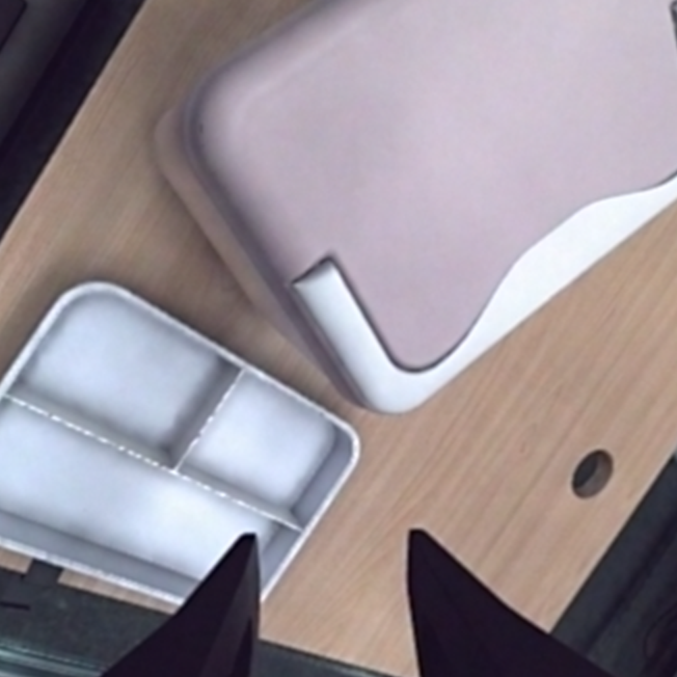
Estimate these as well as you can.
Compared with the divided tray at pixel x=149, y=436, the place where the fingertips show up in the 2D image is lower.
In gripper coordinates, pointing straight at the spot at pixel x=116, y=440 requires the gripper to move down.
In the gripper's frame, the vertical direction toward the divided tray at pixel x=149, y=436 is down.
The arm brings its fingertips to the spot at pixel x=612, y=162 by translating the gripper 0.12 m right, 0.06 m up and 0.16 m forward.
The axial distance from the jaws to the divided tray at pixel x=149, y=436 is 0.22 m.
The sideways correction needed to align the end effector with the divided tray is 0.10 m left.
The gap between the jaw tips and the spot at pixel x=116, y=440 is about 0.25 m.
